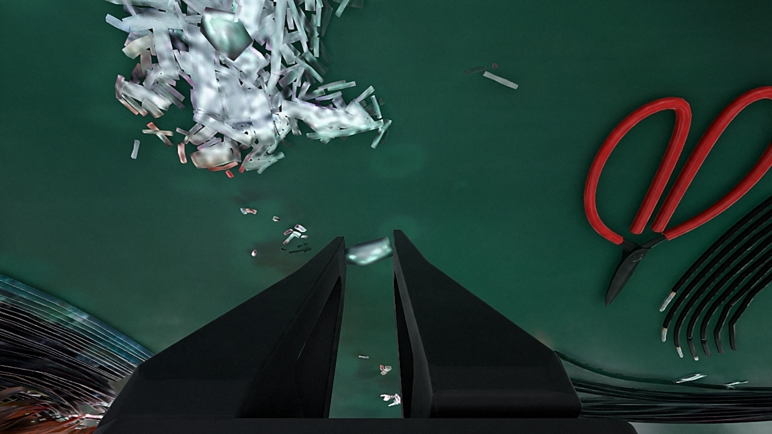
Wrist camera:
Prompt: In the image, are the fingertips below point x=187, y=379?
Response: no

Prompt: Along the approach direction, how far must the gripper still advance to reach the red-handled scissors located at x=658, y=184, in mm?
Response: 40 mm

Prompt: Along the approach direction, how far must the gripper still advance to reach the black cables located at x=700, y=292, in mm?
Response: 51 mm

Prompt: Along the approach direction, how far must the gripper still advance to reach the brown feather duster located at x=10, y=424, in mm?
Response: 10 mm

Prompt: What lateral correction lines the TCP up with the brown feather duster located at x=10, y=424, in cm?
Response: left 24.6 cm

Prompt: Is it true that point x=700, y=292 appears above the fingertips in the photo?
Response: no

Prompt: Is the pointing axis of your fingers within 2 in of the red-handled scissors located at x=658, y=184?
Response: no

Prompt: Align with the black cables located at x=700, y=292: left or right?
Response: right

